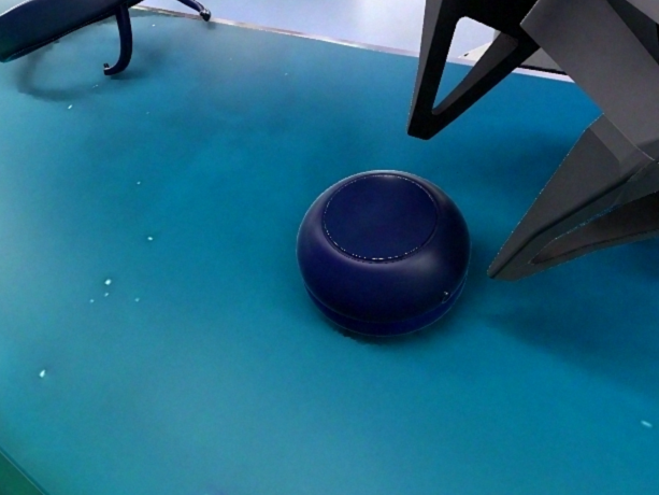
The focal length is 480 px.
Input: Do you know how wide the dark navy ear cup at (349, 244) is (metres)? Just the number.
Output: 0.075
